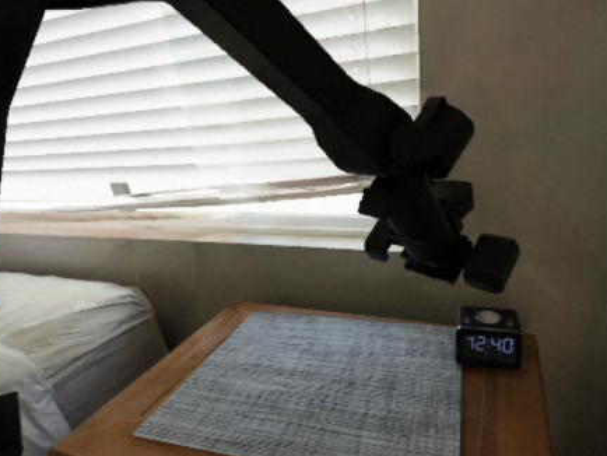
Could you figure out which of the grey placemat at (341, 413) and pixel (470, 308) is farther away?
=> pixel (470, 308)
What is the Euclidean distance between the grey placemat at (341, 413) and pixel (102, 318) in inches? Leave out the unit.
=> 24.4
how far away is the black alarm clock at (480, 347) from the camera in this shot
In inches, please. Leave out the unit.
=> 20.7
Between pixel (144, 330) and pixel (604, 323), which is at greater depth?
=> pixel (144, 330)
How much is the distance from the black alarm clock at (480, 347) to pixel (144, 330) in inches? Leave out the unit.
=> 30.7
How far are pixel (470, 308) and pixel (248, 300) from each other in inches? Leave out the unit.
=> 23.3
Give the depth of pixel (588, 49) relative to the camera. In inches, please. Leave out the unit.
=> 19.7
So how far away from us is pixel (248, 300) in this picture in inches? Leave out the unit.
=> 39.0
